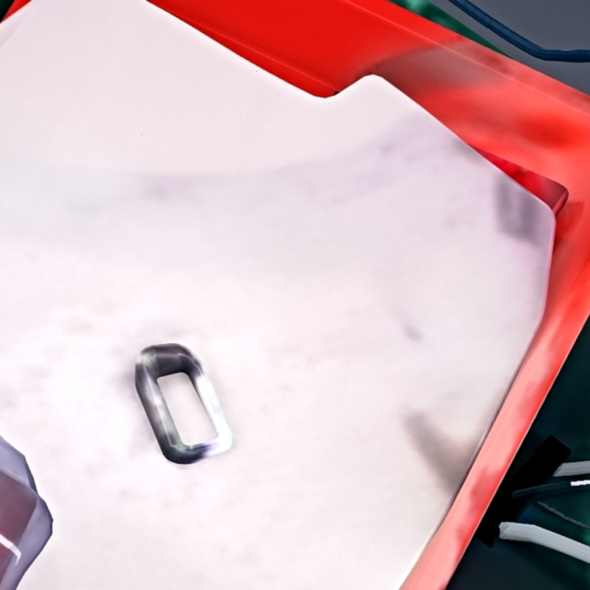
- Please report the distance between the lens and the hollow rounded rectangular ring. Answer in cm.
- Approximately 95.4 cm.
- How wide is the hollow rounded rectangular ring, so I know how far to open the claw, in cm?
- Approximately 2.3 cm.
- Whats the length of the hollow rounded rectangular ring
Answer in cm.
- Approximately 4.0 cm.
